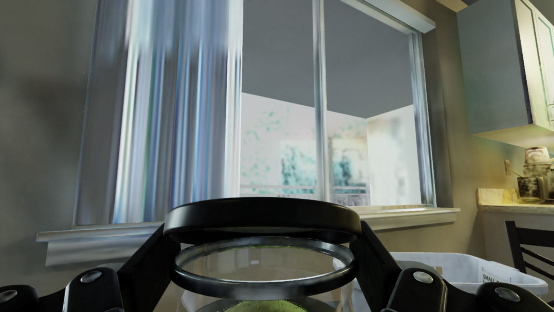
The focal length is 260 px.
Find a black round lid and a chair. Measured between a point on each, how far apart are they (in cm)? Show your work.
Black round lid: at (278, 211), depth ≈ 7.6 cm
Chair: at (528, 236), depth ≈ 82.8 cm
Offset in the image plane ≈ 84.8 cm
Depth offset = 82.8 − 7.6 = 75.2 cm
Straight-line distance = √(offset in the image plane² + depth offset²) = √(84.8² + 75.2²) = 113.3 cm
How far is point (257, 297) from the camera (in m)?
0.071
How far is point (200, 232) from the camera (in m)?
0.130
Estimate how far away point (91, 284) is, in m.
0.069
